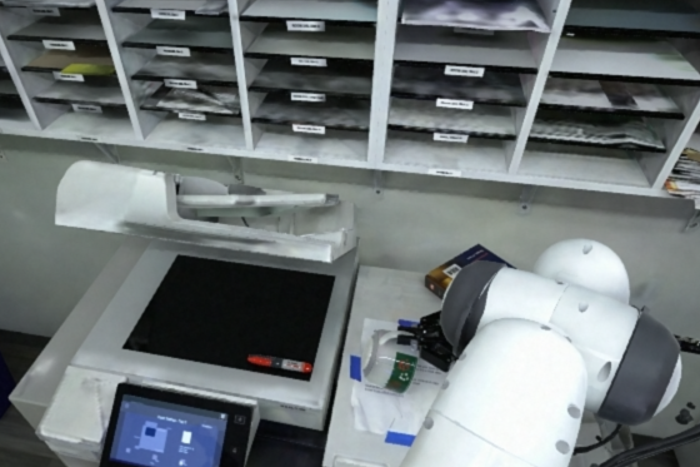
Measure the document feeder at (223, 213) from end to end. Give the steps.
True size ≈ 61.1 cm
Edges: (57, 191), (356, 232)
Size in the image = √((356 − 57)² + (232 − 191)²) = 302 px
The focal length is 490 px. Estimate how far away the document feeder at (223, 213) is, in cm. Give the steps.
Depth = focal length × true size / size in the image = 490 × 61.1 / 302 = 99.1 cm
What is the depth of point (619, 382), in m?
0.419
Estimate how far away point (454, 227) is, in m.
1.401
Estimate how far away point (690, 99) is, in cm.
79.0
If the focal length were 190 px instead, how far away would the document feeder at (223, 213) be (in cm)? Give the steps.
Depth = focal length × true size / size in the image = 190 × 61.1 / 302 = 38.4 cm
